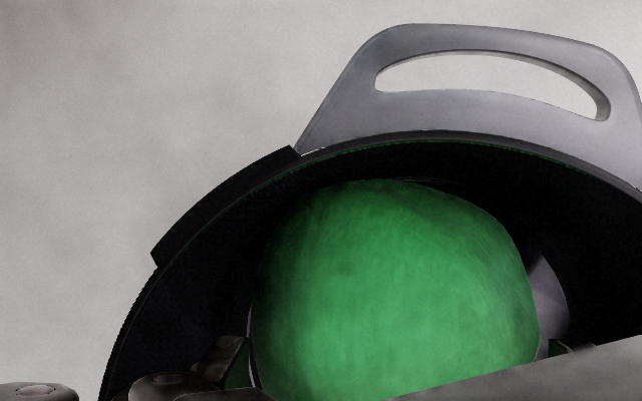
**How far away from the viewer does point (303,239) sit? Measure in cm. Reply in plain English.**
The camera sees point (303,239) at a depth of 14.3 cm.

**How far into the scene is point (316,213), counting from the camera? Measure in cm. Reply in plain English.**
In camera coordinates, point (316,213) has a depth of 14.6 cm.

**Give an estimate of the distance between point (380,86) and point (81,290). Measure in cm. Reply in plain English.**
The Euclidean distance from point (380,86) to point (81,290) measures 10.3 cm.

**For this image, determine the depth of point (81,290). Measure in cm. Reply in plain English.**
Seen from the camera, point (81,290) lies at a depth of 20.8 cm.

